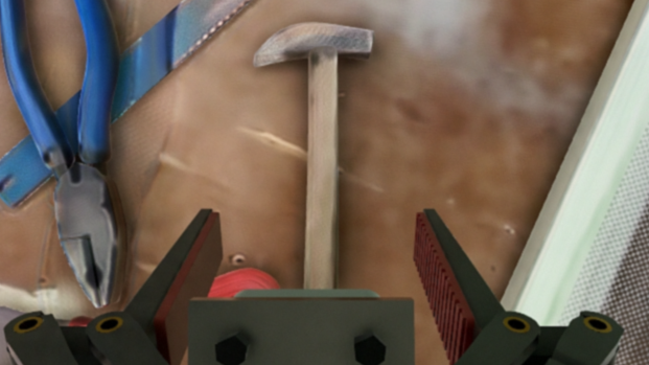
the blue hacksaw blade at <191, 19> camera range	27.7 centimeters.
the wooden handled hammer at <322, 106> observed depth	25.8 centimeters.
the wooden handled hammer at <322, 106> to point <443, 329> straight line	14.7 centimeters.
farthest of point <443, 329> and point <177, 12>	Point <177, 12>.
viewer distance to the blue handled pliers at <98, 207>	25.4 centimeters.
